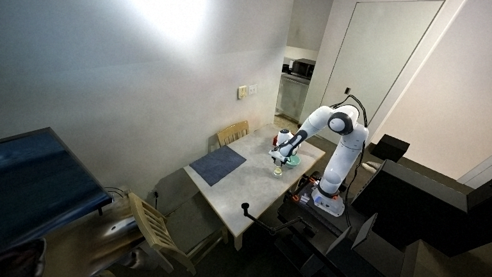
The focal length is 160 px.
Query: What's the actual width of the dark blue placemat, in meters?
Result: 0.41
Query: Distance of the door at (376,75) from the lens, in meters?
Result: 2.11
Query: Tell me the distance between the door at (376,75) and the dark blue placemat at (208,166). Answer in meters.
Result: 2.49
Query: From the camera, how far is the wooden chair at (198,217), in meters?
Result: 1.35
